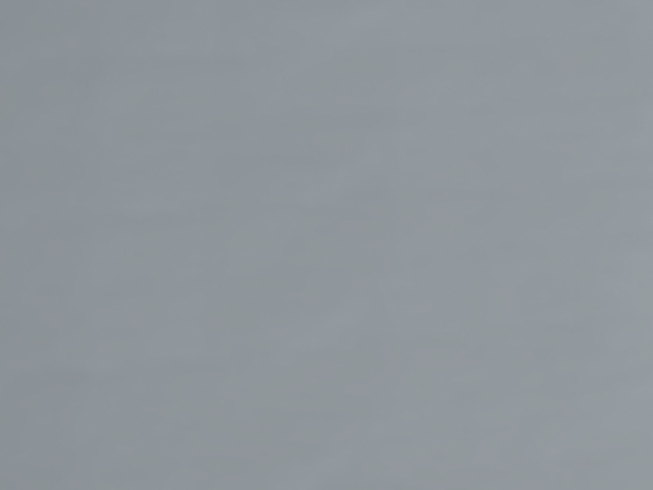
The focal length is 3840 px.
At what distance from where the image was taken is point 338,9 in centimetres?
56.4

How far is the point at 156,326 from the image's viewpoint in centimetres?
56.3

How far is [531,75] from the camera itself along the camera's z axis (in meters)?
0.585

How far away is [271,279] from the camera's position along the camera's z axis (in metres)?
0.571

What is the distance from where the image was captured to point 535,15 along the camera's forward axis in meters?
0.582

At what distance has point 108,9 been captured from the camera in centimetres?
54.4

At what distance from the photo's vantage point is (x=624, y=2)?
1.935 ft

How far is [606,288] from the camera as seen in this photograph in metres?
0.603

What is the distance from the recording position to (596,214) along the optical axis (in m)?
0.598

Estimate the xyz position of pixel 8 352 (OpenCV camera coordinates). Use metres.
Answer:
(-0.045, 0.015, 0.552)
